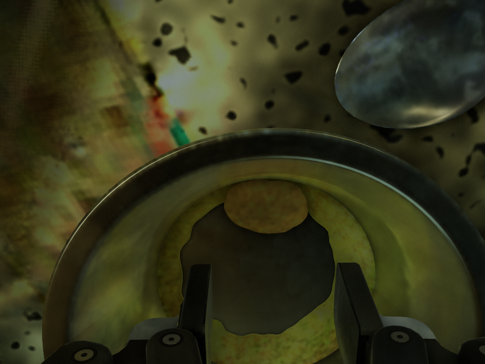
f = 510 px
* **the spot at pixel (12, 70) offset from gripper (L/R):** 4 in to the left.
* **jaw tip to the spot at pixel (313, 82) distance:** 3 in.
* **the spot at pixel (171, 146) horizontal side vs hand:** Left.
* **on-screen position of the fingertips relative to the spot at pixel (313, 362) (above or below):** Above.
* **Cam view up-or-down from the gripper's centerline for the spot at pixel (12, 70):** Up.
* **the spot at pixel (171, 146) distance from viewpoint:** 7 in.
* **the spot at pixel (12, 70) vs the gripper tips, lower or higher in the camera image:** Higher.
